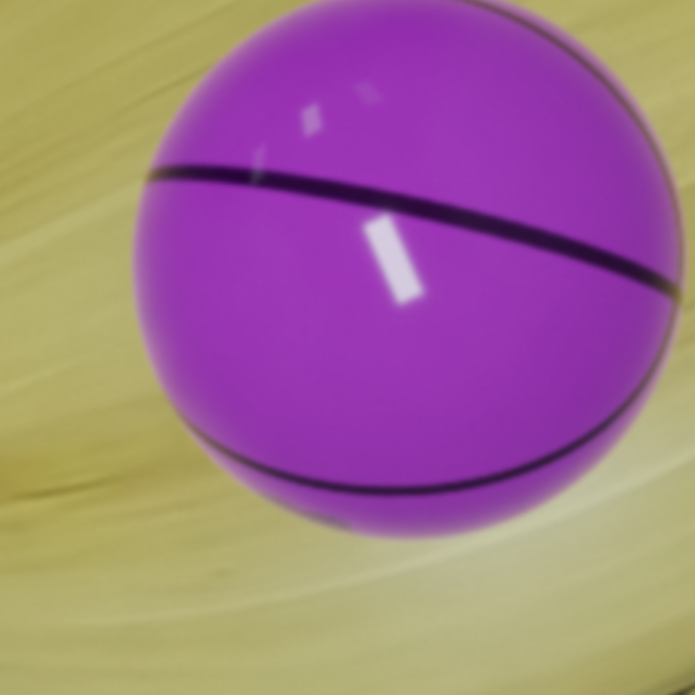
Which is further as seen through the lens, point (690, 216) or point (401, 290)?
point (690, 216)

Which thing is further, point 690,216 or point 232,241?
point 690,216

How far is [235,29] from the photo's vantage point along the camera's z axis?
229mm

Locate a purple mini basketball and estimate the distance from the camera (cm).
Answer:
(315,290), 9.3 cm

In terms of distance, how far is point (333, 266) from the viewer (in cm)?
9.1

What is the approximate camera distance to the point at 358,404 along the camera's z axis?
0.097m

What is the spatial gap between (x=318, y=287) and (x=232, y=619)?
0.627 feet

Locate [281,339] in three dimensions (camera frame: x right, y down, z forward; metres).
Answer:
(-0.010, -0.001, 0.097)

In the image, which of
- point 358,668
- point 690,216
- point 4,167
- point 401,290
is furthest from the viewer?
point 4,167

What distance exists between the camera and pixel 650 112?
20.1 cm

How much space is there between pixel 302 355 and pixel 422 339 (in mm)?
18

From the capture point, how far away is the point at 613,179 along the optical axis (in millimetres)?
95

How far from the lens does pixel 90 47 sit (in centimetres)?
24.2

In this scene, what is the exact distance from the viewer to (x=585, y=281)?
0.093 m

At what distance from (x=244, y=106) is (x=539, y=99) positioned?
0.049 m

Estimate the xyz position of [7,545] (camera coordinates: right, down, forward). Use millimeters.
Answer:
(-149, 99, 257)

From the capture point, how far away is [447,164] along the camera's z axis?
8.9cm

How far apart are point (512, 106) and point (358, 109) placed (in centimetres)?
2.4
